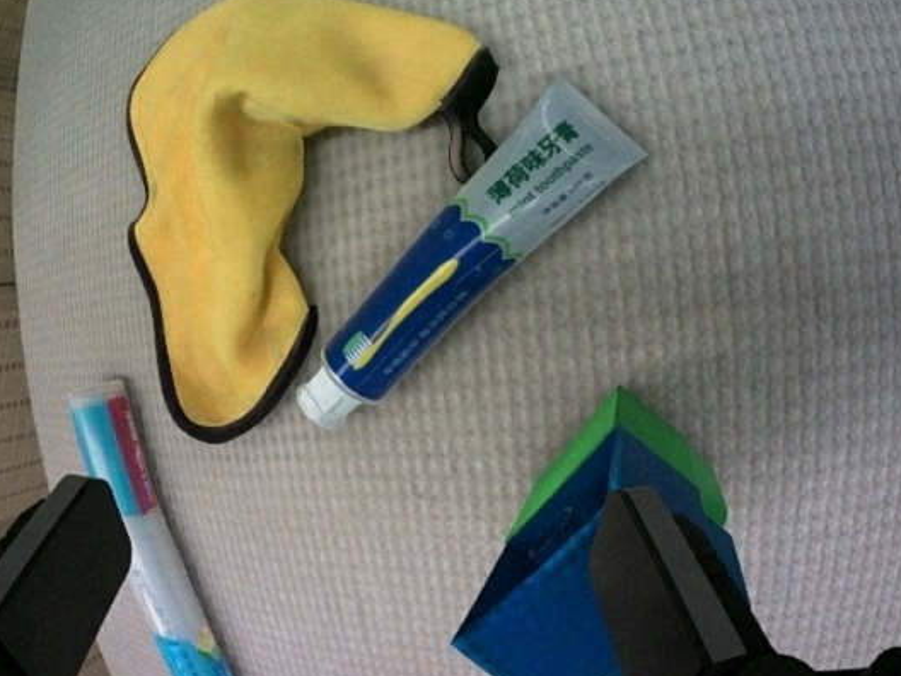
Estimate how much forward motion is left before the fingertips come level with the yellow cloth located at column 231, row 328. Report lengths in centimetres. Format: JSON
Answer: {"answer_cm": 17.5}
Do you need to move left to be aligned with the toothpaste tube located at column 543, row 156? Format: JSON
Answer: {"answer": false}
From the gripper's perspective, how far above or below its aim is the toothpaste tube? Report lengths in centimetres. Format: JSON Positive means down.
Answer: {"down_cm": -5.0}
